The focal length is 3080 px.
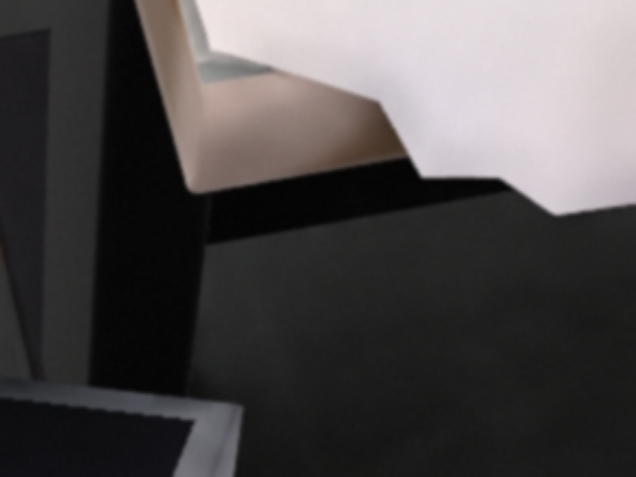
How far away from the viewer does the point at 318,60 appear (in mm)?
628

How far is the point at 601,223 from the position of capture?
1533mm

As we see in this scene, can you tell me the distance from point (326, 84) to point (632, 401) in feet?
2.86

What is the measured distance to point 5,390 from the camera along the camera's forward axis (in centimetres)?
83.4

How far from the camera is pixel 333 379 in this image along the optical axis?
1476 mm

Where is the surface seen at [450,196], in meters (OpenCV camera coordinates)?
(0.059, -0.019, 1.389)

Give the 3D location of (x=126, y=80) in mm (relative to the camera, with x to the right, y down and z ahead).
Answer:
(-66, -55, 1068)

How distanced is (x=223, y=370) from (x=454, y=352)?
0.11 m

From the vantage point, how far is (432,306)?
1.50m

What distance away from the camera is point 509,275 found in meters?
1.51

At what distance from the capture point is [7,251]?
1447 millimetres

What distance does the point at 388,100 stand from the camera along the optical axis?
63.1 centimetres

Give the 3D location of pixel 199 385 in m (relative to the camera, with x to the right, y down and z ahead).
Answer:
(-0.057, 0.070, 1.468)

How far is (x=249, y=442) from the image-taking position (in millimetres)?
1455
